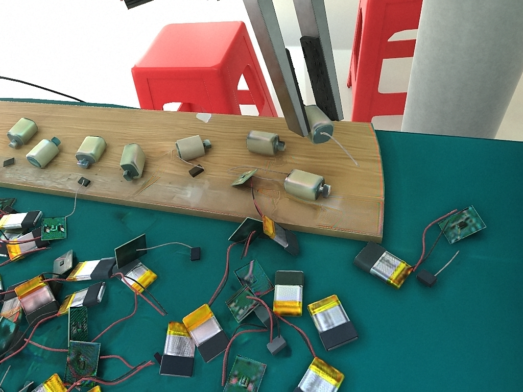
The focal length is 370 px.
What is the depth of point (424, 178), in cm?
29.4
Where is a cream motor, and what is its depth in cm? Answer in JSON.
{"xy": [323, 122], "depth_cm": 23.4}
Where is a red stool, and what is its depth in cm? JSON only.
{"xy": [214, 70], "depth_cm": 100.3}
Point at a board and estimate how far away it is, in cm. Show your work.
Pixel: (77, 366)
Endpoints: (66, 362), (97, 366)
Size in the image = √((97 − 66)² + (366 − 362)²) = 31 px
Actual size ≈ 1.9 cm
Depth = focal length × actual size / size in the image = 370 × 1.9 / 31 = 22.7 cm
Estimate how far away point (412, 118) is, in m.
0.65
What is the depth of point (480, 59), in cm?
50.6
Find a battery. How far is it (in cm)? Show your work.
Pixel: (332, 318)
Endpoints: (323, 299), (343, 345)
Size in the image = √((343 − 323)² + (345 − 299)²) = 50 px
Actual size ≈ 3.0 cm
Depth = focal length × actual size / size in the image = 370 × 3.0 / 50 = 22.2 cm
